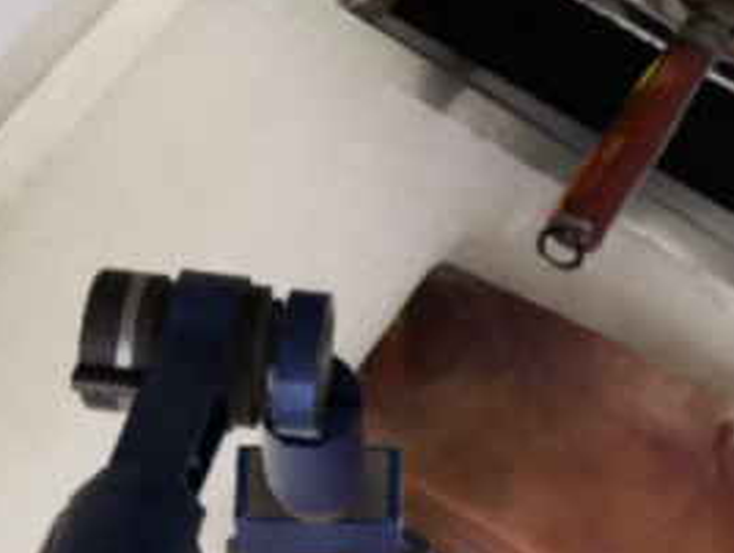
[request] distance from camera to point column 540, row 408, in meters?
[reply] 1.34
[request] Given 2 meters, is point column 50, row 537 nearer the camera than that? Yes or no?
[reply] Yes.
[request] what is distance between point column 617, row 199 and point column 485, row 348
I need it in meters.
[reply] 0.19
[request] How far is point column 235, row 389 from where the picture was taken, in meters?
[reply] 0.94
